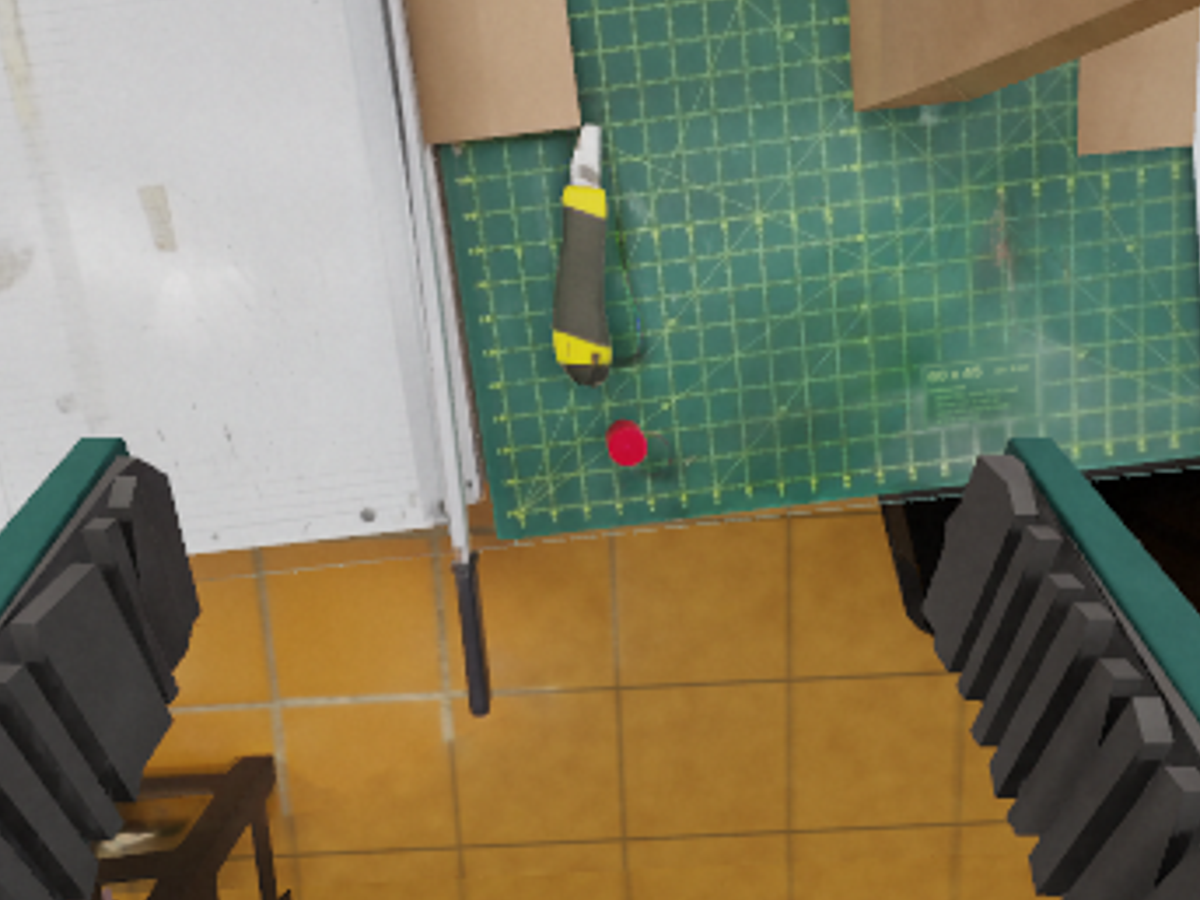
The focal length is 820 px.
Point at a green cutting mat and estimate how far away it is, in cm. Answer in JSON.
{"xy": [991, 309], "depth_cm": 61.3}
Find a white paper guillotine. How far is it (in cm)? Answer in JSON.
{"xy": [148, 92], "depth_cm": 54.5}
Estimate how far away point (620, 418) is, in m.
0.626
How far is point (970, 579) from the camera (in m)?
0.080
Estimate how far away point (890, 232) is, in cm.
60.3
